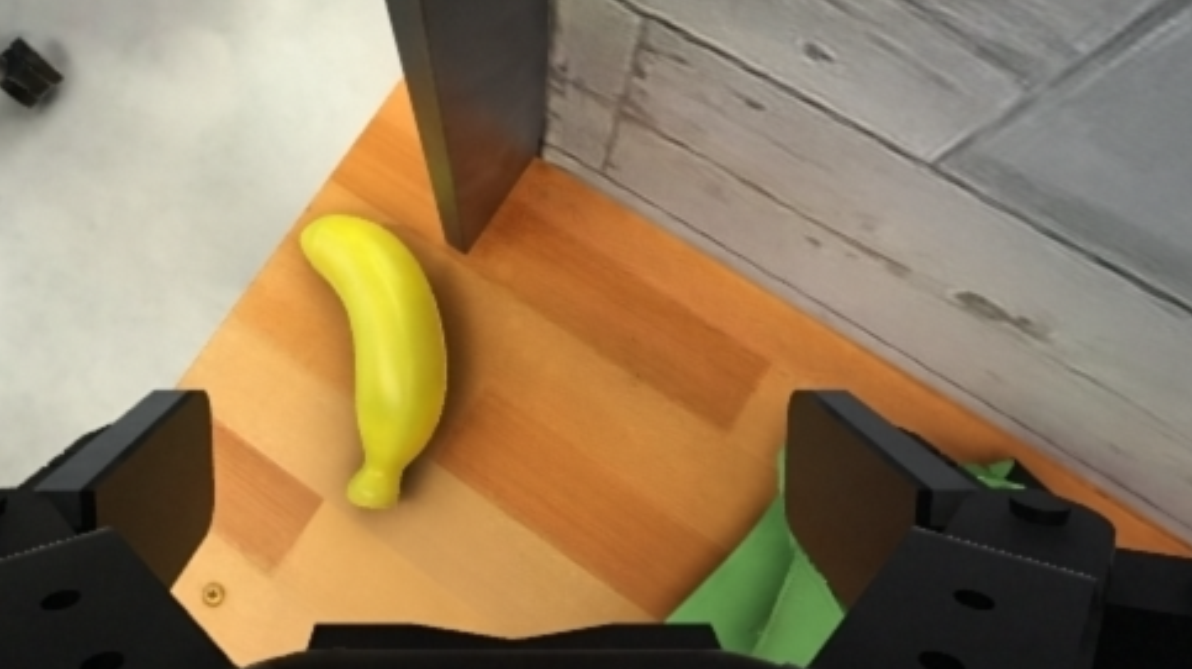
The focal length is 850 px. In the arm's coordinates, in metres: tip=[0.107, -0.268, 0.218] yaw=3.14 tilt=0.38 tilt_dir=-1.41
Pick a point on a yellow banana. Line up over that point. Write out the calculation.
Yellow banana: pixel (410, 334)
Spot straight below the gripper: (520, 441)
Gap right in the image ≈ -0.033 m
Gap up in the image ≈ 0.032 m
Image right, in the arm's axes = (cos(yaw), sin(yaw)) = (cos(3.14), sin(3.14)) = (-1.000, 0.002)
Image up, in the arm's axes = (-sin(yaw), cos(yaw)) = (-0.002, -1.000)
Move = gap right × image right + gap up × image up = -0.033 × (-1.000, 0.002) + 0.032 × (-0.002, -1.000) = (0.033, -0.032) m
Goal = tip + move = (0.107, -0.268) + (0.033, -0.032) = (0.140, -0.300) m
Distance to move = √(0.033² + (-0.032)²) = 0.046 m
Lined up before the move (within 0.02 m)? 0.046 ≥ 0.02, so no
